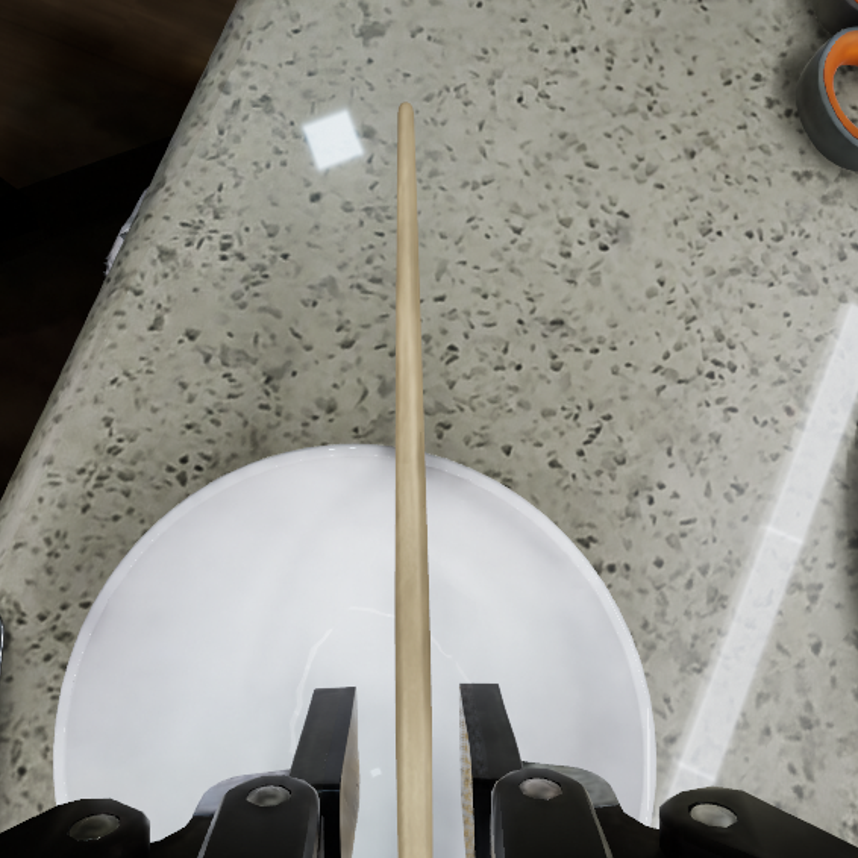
the wooden chopstick approach-axis distance ahead of gripper: 1.0 inches
horizontal and vertical gripper correction for the wooden chopstick: 0.0 inches right, 1.3 inches up
the spot at (637,337) gripper-relative location: 2.7 inches right, 3.1 inches up, 3.8 inches forward
